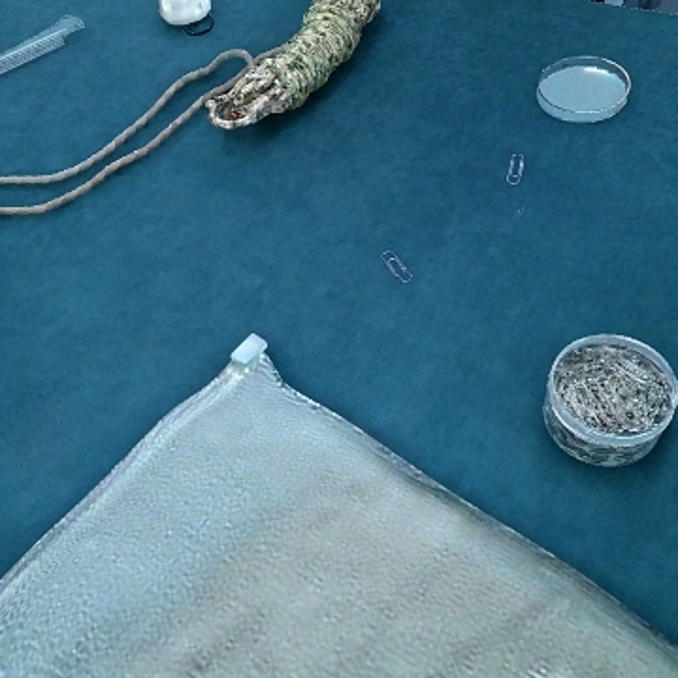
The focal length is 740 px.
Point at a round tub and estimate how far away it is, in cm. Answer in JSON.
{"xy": [592, 439], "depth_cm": 35.4}
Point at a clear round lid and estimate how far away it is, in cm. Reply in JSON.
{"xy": [599, 100], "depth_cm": 51.5}
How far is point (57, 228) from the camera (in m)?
0.54
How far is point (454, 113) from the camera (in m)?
0.53
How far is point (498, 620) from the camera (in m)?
0.32
